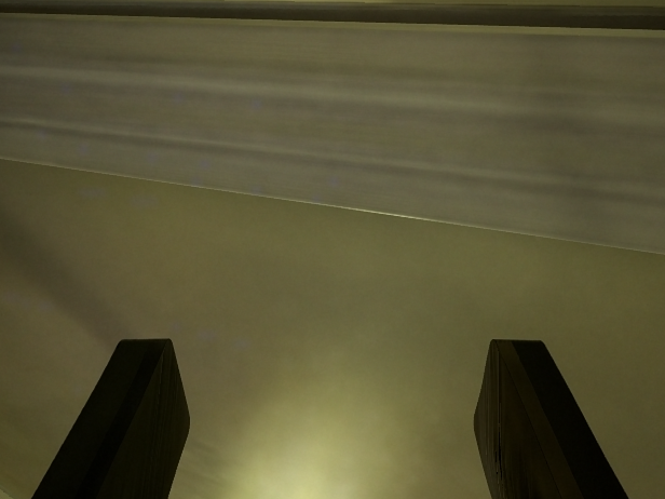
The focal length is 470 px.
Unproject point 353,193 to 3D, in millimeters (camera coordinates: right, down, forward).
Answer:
(8, -21, 178)

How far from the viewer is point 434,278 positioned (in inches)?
8.46

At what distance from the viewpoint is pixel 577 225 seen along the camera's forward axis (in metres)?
0.155

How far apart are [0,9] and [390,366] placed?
9.92 inches

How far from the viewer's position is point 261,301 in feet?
0.896

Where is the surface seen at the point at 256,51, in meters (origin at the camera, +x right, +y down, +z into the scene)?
(-0.026, -0.068, 0.163)

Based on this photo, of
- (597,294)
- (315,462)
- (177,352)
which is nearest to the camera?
(597,294)

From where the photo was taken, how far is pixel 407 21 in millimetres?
147

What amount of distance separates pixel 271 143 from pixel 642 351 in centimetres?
18.0

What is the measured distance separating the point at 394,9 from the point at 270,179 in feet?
0.251

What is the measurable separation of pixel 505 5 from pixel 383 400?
236 millimetres

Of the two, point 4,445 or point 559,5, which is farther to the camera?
point 4,445

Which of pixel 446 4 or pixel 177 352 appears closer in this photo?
pixel 446 4

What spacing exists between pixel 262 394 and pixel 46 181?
0.202 m

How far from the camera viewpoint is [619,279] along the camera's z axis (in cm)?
18.2

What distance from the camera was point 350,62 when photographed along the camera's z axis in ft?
0.503

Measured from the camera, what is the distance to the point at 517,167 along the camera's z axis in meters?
0.151

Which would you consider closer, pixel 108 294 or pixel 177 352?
pixel 108 294

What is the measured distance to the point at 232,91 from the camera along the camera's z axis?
0.572 ft

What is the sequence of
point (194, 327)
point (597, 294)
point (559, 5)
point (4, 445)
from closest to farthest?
1. point (559, 5)
2. point (597, 294)
3. point (194, 327)
4. point (4, 445)

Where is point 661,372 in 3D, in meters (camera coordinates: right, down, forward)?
(0.146, 0.054, 0.207)

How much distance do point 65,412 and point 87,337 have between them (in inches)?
9.10

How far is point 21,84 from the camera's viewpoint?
0.687 ft
